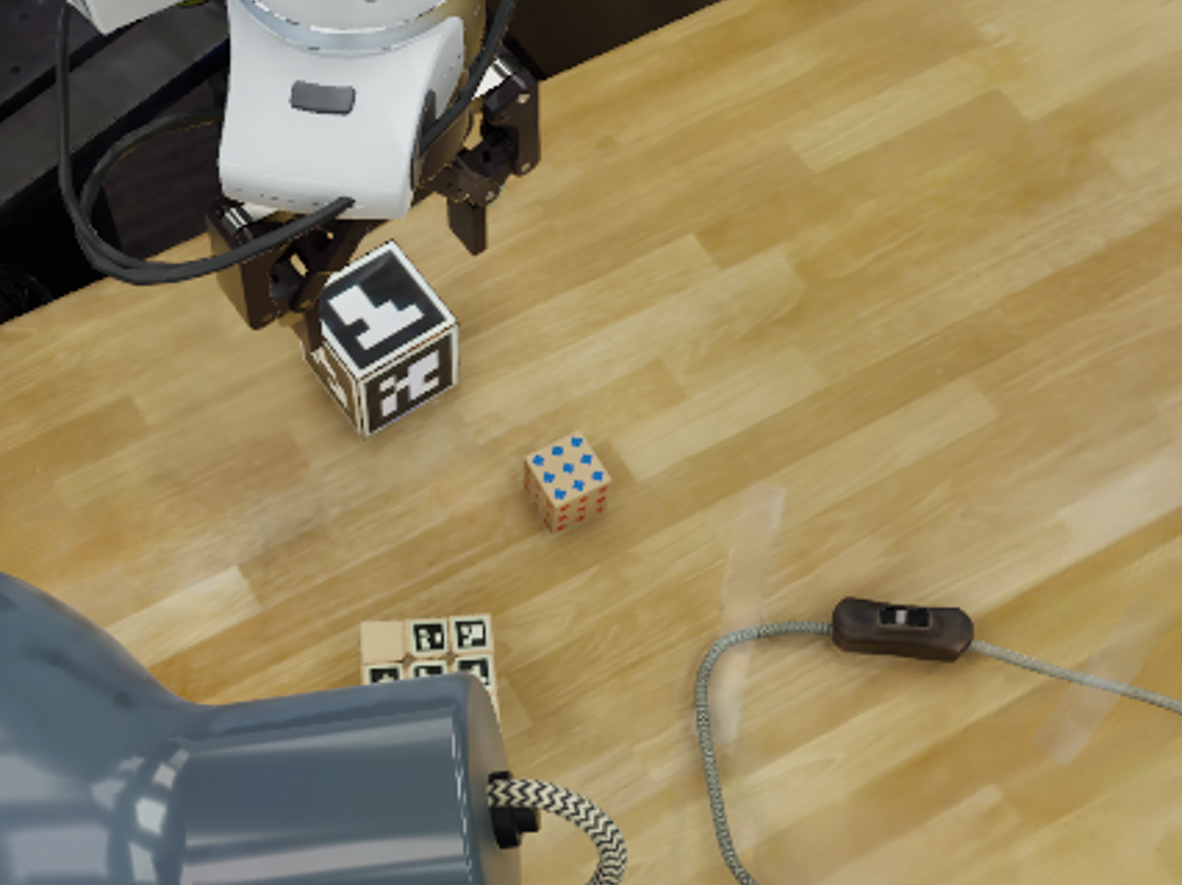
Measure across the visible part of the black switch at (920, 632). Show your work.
True span ≈ 6.2 cm
Edges: (829, 622), (973, 638)
Apparent span = √((973 - 829)² + (638 - 622)²) = 145 px
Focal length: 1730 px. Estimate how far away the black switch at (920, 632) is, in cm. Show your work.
Depth = focal length × true span / apparent span = 1730 × 6.2 / 145 = 74.0 cm
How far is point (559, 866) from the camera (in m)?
0.739
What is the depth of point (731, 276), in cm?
86.3
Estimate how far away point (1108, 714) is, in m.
0.758
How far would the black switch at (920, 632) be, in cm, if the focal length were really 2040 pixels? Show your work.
Depth = focal length × true span / apparent span = 2040 × 6.2 / 145 = 87.2 cm
